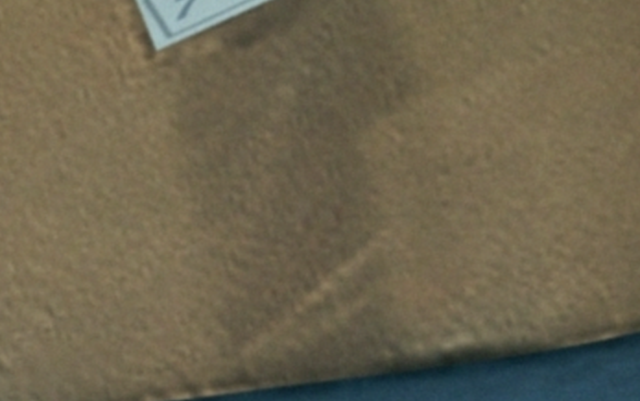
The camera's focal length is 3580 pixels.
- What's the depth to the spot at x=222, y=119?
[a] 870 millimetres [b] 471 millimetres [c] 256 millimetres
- [a]
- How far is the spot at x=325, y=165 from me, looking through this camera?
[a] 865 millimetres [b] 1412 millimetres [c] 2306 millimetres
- [a]
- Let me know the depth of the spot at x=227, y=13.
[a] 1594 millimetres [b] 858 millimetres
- [b]
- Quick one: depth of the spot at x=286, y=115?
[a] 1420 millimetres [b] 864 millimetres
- [b]
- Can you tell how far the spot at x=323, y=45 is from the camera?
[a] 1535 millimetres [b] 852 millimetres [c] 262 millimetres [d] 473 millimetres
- [b]
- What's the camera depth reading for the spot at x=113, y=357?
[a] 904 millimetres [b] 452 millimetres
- [a]
